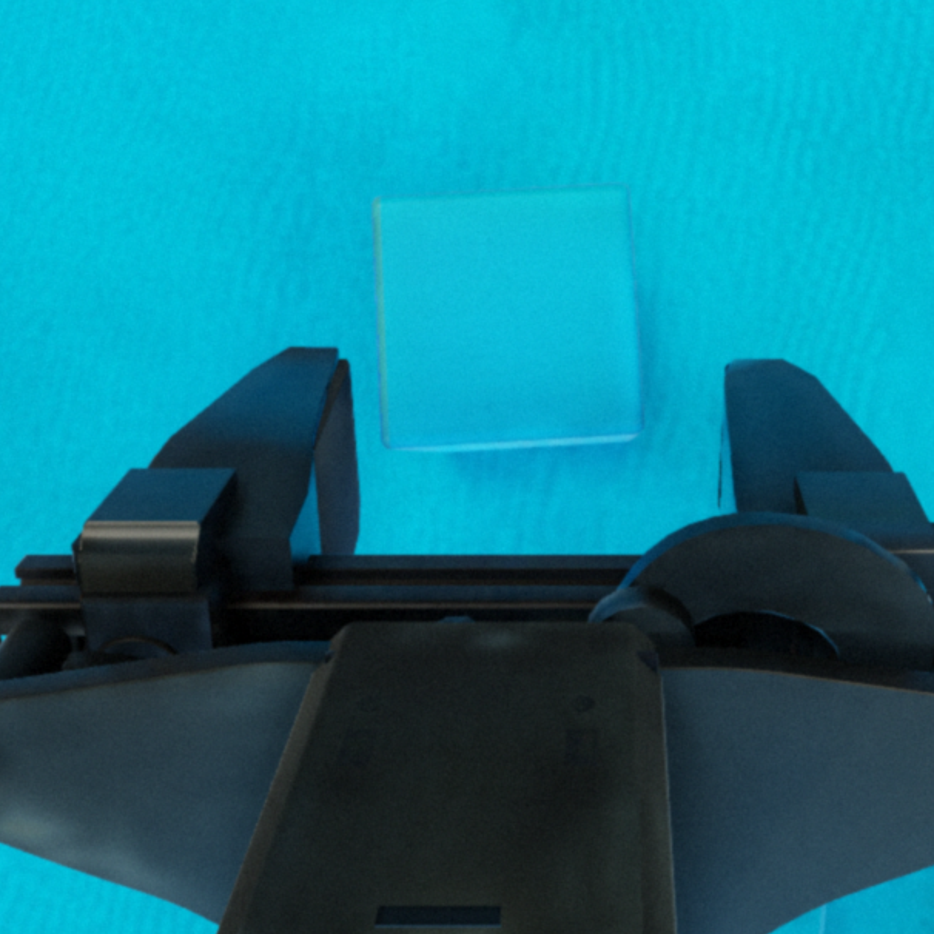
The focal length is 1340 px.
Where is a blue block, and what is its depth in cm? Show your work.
Position in the image: (469, 315)
Endpoints: (376, 326), (637, 311)
Apparent size = √((637 - 376)² + (326 - 311)²) = 261 px
Real size ≈ 3.0 cm
Depth = focal length · real size / apparent size = 1340 · 3.0 / 261 = 15.4 cm
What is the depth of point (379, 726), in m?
0.10
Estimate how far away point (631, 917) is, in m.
0.08
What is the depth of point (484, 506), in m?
0.21
